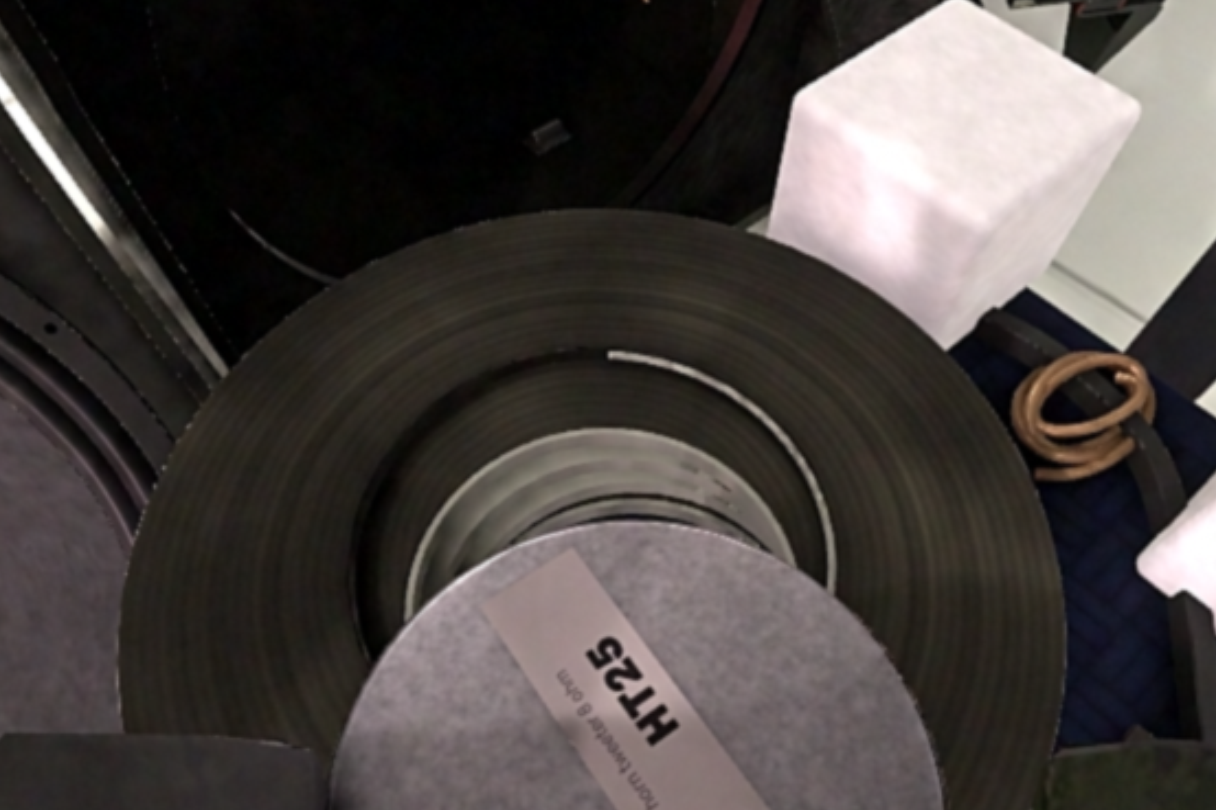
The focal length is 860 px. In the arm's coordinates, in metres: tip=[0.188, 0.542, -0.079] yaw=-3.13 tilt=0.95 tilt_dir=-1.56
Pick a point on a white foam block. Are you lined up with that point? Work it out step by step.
White foam block: at (949, 178)
Where the gripper would land if lowered straight down: (670, 749)
Error right in the image ~ 0.079 m
Error up in the image ~ 0.158 m
Image right, in the arm's axes = (cos(yaw), sin(yaw)) = (cos(-3.13), sin(-3.13)) = (-1.000, -0.012)
Image up, in the arm's axes = (-sin(yaw), cos(yaw)) = (0.012, -1.000)
Move = error right * image right + error up * image up = 0.079 * (-1.000, -0.012) + 0.158 * (0.012, -1.000) = (-0.077, -0.159) m
Goal = tip + move = (0.188, 0.542) + (-0.077, -0.159) = (0.111, 0.383) m
Length of the move = sqrt((-0.077)**2 + (-0.159)**2) = 0.177 m
Lined up (within 0.02 m)? 0.177 >= 0.02, so no
